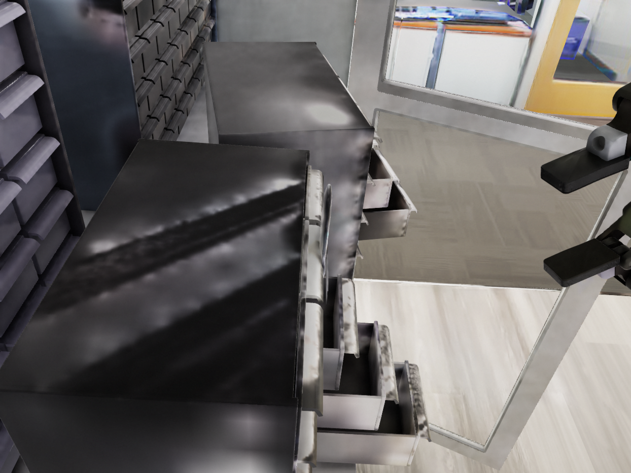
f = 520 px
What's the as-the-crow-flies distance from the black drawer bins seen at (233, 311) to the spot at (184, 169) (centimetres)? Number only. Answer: 14.0
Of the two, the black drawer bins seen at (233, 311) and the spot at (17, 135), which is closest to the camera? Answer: black drawer bins seen at (233, 311)
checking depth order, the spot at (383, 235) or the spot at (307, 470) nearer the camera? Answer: spot at (307, 470)
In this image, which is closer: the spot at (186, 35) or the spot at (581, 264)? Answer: spot at (581, 264)
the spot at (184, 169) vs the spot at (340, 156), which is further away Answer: spot at (340, 156)
